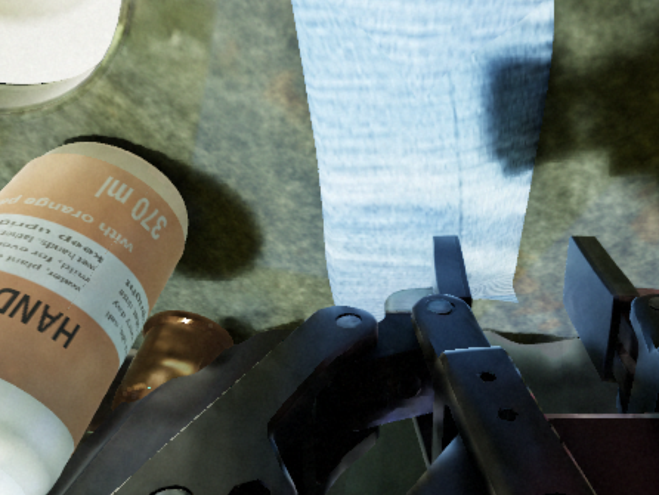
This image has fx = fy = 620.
Quick one: depth of point x=67, y=454 in centimeters?
20.5
Could you check if the hand soap bottle seen at x=6, y=370 is closer to the camera than 8 centimeters? Reply YES or NO.
NO
Which one is less deep in the scene, point x=33, y=339 or point x=151, y=254?
point x=33, y=339
Please estimate how far point x=198, y=466 lies from the hand soap bottle seen at x=6, y=370. (Unit: centimeters)
12.1
Can you tell me which is farther away, point x=299, y=374 or point x=334, y=99?
point x=334, y=99
Depth estimate for point x=198, y=466, please. (Unit: centimeters)
8.8
What depth would a depth sensor at the camera report for point x=325, y=86 in centimeters?
20.8
